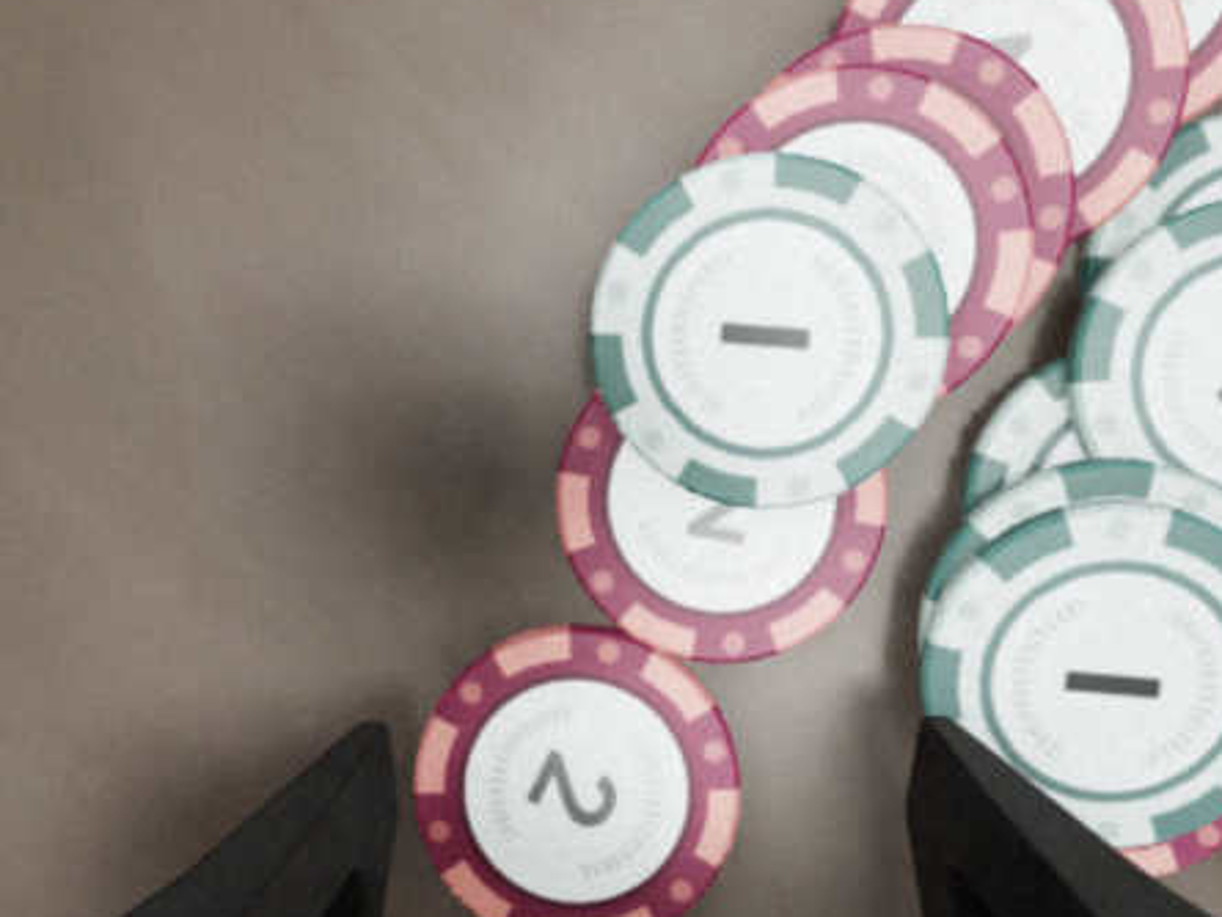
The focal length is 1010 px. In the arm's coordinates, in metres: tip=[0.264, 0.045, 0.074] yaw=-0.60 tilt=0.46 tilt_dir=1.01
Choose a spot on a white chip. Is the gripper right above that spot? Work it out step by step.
White chip: pixel (785, 279)
Spot straight below the gripper: (649, 735)
Gap right in the image ≈ 0.014 m
Gap up in the image ≈ 0.054 m
Image right, in the arm's axes = (cos(yaw), sin(yaw)) = (cos(-0.60), sin(-0.60)) = (0.825, -0.565)
Image up, in the arm's axes = (-sin(yaw), cos(yaw)) = (0.565, 0.825)
Move = gap right × image right + gap up × image up = 0.014 × (0.825, -0.565) + 0.054 × (0.565, 0.825) = (0.042, 0.037) m
Goal = tip + move = (0.264, 0.045) + (0.042, 0.037) = (0.306, 0.082) m
Distance to move = √(0.042² + 0.037²) = 0.056 m
Lined up (within 0.02 m)? 0.056 ≥ 0.02, so no
